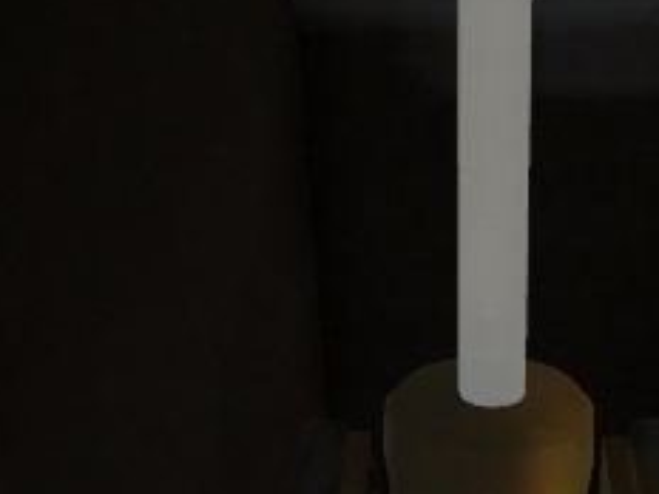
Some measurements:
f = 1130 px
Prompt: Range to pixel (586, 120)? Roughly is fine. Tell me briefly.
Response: 20 cm, roughly.

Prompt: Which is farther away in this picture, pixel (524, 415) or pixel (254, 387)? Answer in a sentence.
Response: I'd go with pixel (254, 387).

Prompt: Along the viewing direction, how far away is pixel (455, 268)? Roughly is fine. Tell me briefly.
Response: About 22 cm.

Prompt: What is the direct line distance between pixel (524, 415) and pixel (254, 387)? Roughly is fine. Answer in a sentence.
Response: I get 11 cm.

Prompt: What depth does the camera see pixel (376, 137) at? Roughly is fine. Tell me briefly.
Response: Roughly 21 cm.

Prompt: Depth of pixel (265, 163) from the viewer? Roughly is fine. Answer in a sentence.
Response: It's roughly 20 cm from the lens.

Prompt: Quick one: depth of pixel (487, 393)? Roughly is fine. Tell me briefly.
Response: 10 cm or so.

